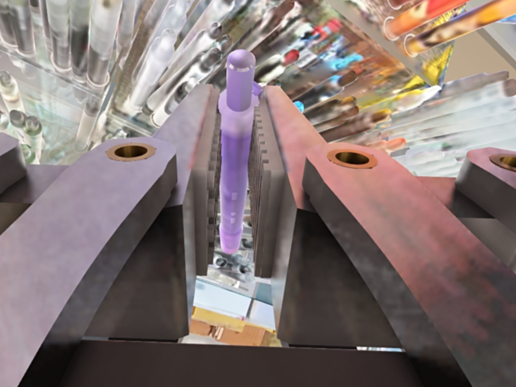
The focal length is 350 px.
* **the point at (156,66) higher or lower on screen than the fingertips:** higher
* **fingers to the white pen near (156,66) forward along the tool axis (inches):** 3.1
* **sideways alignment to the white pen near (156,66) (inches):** 1.5 left
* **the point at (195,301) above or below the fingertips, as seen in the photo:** below
